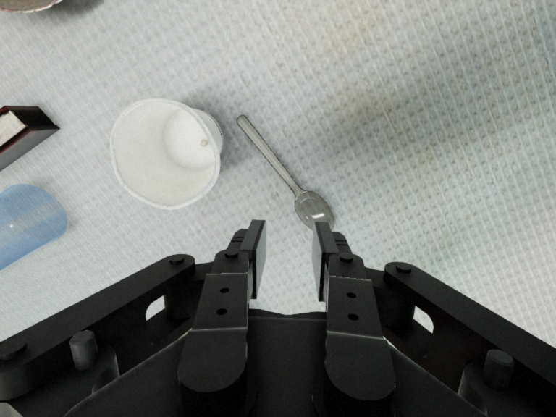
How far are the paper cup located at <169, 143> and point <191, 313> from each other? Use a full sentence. The direct distance between the paper cup located at <169, 143> and point <191, 313> works out to 20.8 centimeters.
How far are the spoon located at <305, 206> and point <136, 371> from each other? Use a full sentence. The direct distance between the spoon located at <305, 206> and point <136, 371> works out to 24.1 centimeters.
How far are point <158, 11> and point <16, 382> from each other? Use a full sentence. The direct distance between point <158, 11> and point <16, 382> works out to 27.7 centimeters.
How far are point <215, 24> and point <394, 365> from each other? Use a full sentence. The direct distance between point <215, 24> and point <394, 365> works out to 27.4 centimeters.
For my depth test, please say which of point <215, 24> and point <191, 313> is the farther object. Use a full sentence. Of the pair point <215, 24> and point <191, 313>, the one farther out is point <215, 24>.
